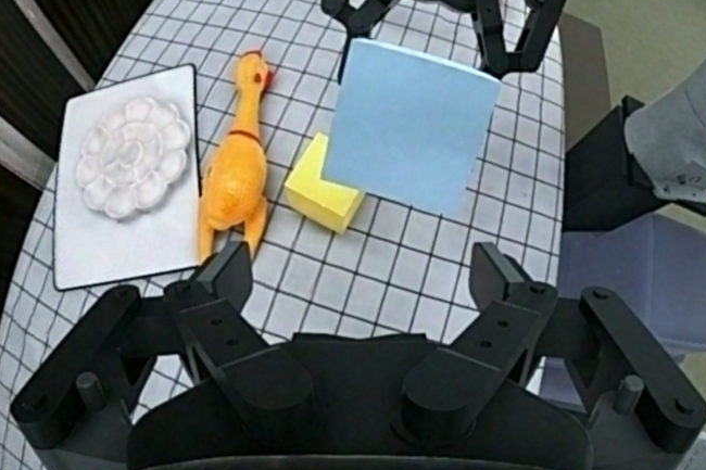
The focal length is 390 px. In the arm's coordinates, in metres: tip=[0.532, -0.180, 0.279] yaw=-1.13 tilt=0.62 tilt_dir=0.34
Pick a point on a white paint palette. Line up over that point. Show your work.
White paint palette: at (133, 150)
Going straight down, the gripper lands at: (342, 310)
Gap right in the image ≈ -0.288 m
Gap up in the image ≈ 0.189 m
Image right, in the arm's axes = (cos(yaw), sin(yaw)) = (cos(-1.13), sin(-1.13)) = (0.427, -0.904)
Image up, in the arm's axes = (-sin(yaw), cos(yaw)) = (0.904, 0.427)
Move = gap right · image right + gap up · image up = -0.288 · (0.427, -0.904) + 0.189 · (0.904, 0.427) = (0.048, 0.341) m
Goal = tip + move = (0.532, -0.180) + (0.048, 0.341) = (0.580, 0.161) m
Length of the move = √(0.048² + 0.341²) = 0.344 m
Lined up before moving (within 0.02 m)? 0.344 ≥ 0.02, so no
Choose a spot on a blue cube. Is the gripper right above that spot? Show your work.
Blue cube: at (412, 121)
Going straight down, the gripper lands at: (342, 310)
Gap right in the image ≈ 0.024 m
Gap up in the image ≈ 0.064 m
Image right, in the arm's axes = (cos(yaw), sin(yaw)) = (cos(-1.13), sin(-1.13)) = (0.427, -0.904)
Image up, in the arm's axes = (-sin(yaw), cos(yaw)) = (0.904, 0.427)
Move = gap right · image right + gap up · image up = 0.024 · (0.427, -0.904) + 0.064 · (0.904, 0.427) = (0.068, 0.006) m
Goal = tip + move = (0.532, -0.180) + (0.068, 0.006) = (0.600, -0.174) m
Length of the move = √(0.068² + 0.006²) = 0.068 m
Lined up (within 0.02 m)? 0.068 ≥ 0.02, so no
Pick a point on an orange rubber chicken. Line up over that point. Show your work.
Orange rubber chicken: at (247, 174)
Going straight down, the gripper lands at: (342, 310)
Gap right in the image ≈ -0.107 m
Gap up in the image ≈ 0.136 m
Image right, in the arm's axes = (cos(yaw), sin(yaw)) = (cos(-1.13), sin(-1.13)) = (0.427, -0.904)
Image up, in the arm's axes = (-sin(yaw), cos(yaw)) = (0.904, 0.427)
Move = gap right · image right + gap up · image up = -0.107 · (0.427, -0.904) + 0.136 · (0.904, 0.427) = (0.077, 0.155) m
Goal = tip + move = (0.532, -0.180) + (0.077, 0.155) = (0.609, -0.025) m
Length of the move = √(0.077² + 0.155²) = 0.173 m
Lined up before moving (within 0.02 m)? 0.173 ≥ 0.02, so no
